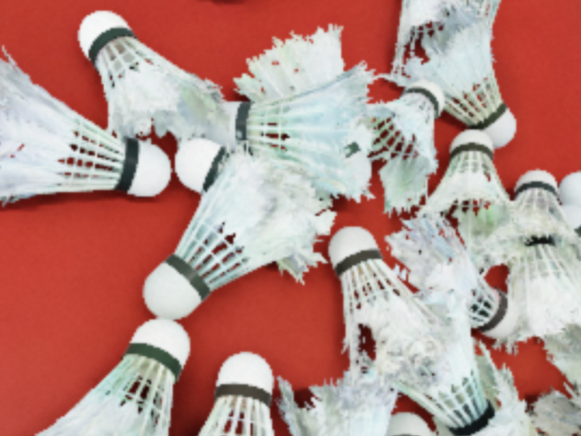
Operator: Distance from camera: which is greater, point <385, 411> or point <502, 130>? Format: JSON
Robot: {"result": "point <502, 130>"}
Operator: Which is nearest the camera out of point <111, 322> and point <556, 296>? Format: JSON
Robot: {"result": "point <111, 322>"}
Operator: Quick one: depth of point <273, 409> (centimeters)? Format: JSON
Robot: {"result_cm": 28.7}
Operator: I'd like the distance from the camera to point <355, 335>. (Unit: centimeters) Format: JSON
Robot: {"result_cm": 29.5}
